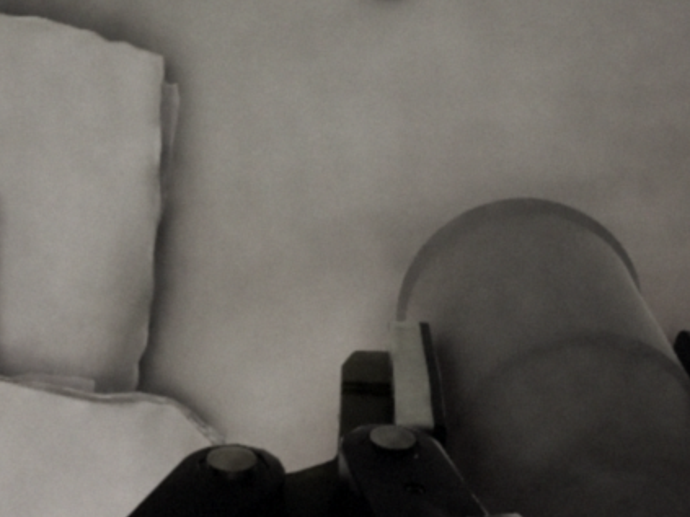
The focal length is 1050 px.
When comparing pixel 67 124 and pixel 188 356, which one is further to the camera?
pixel 188 356

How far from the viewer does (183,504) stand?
0.109m

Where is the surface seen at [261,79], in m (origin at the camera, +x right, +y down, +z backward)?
(-0.018, -0.039, -0.230)

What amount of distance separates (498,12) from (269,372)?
99 mm

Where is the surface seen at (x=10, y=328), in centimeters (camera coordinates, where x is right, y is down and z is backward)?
(-7.6, 1.6, -24.0)

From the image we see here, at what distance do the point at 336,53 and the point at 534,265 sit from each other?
85 mm

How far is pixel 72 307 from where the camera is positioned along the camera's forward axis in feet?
0.783

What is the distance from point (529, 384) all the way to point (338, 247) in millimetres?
111

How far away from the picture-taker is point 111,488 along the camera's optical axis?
24.3 centimetres

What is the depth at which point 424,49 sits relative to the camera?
228 millimetres

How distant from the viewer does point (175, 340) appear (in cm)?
25.0

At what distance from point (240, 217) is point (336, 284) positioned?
27 mm

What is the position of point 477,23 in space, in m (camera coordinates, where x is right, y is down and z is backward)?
(0.028, -0.050, -0.226)

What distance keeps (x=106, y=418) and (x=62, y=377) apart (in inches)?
0.71

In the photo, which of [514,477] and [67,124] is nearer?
[514,477]

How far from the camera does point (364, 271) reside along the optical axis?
24.4cm

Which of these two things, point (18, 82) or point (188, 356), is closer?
point (18, 82)

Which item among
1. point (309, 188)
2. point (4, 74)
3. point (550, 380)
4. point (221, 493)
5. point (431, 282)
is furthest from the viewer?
point (309, 188)

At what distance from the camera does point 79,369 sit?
244mm

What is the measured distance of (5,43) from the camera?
214mm

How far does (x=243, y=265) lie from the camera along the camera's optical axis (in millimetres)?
244

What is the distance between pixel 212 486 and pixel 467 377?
4.5 centimetres

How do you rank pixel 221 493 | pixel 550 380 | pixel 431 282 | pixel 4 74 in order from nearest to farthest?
1. pixel 221 493
2. pixel 550 380
3. pixel 431 282
4. pixel 4 74
